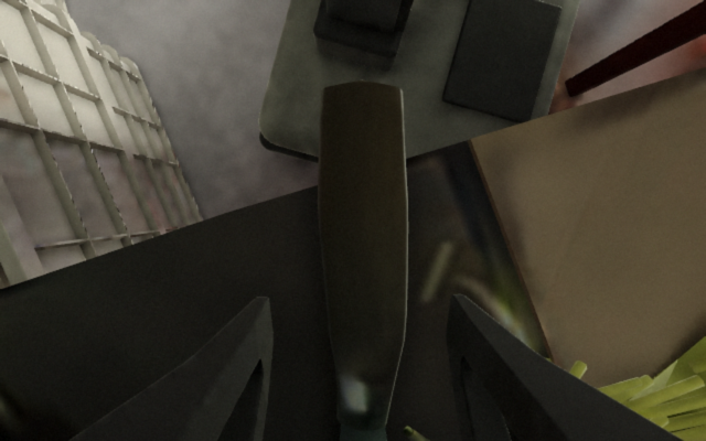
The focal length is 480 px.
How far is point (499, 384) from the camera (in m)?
0.08
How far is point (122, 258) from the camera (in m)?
0.15
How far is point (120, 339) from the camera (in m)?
0.15
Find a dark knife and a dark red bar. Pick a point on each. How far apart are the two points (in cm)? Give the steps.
Dark knife: pixel (360, 265), depth: about 13.1 cm
Dark red bar: pixel (695, 21), depth: about 61.5 cm
Gap across the image: about 51.6 cm
Depth gap = 61.5 - 13.1 = 48.4 cm
Straight-line distance = sqrt(gap across the image^2 + depth gap^2) = sqrt(51.6^2 + 48.4^2) = 70.7 cm
